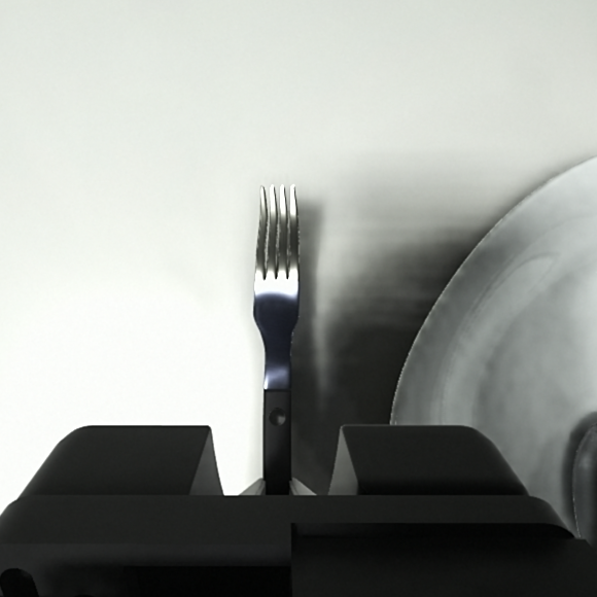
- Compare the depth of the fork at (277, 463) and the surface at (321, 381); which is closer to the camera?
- The fork at (277, 463).
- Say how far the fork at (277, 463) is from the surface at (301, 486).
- 0.016 m.
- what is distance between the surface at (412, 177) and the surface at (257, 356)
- 0.117 m.
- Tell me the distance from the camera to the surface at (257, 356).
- 0.174 m.
